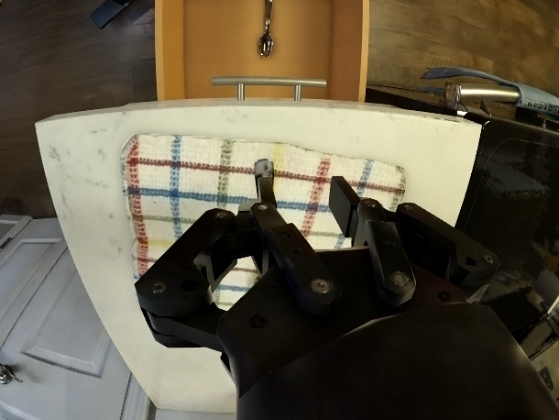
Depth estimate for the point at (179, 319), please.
7.7 cm
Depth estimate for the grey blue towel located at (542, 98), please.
31.5 cm
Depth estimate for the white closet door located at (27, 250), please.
89.0 cm
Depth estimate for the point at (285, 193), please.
26.0 cm
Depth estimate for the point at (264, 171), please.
24.4 cm
